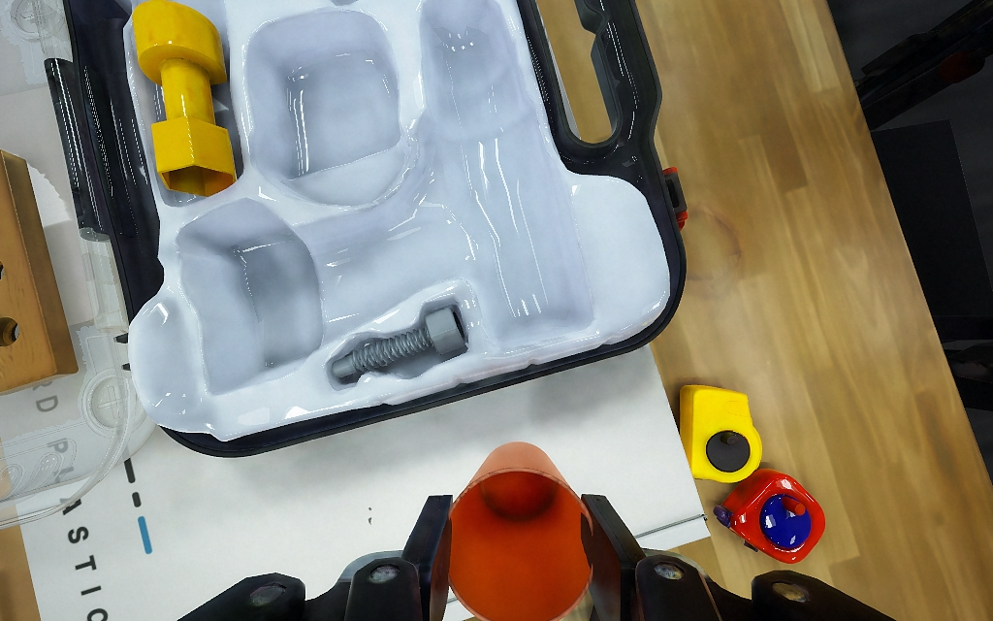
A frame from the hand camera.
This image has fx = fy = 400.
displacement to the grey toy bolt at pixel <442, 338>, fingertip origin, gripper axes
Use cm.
The grey toy bolt at pixel <442, 338> is 2.6 cm left, 5.6 cm up and 2.9 cm forward.
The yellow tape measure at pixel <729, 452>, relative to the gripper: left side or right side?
Right, judging by the image.
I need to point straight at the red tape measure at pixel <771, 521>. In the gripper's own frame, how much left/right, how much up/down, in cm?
The alignment correction needed for the red tape measure at pixel <771, 521> in the end effector's frame is 18.9 cm right and 7.5 cm down.
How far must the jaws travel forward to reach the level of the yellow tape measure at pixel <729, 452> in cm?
That'd be 16.8 cm.
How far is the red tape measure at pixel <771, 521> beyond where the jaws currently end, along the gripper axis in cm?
Looks like 17.1 cm.
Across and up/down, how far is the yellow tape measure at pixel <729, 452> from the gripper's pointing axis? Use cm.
To line the gripper up with the yellow tape measure at pixel <729, 452> in its own frame, it should move 16.0 cm right and 2.7 cm down.
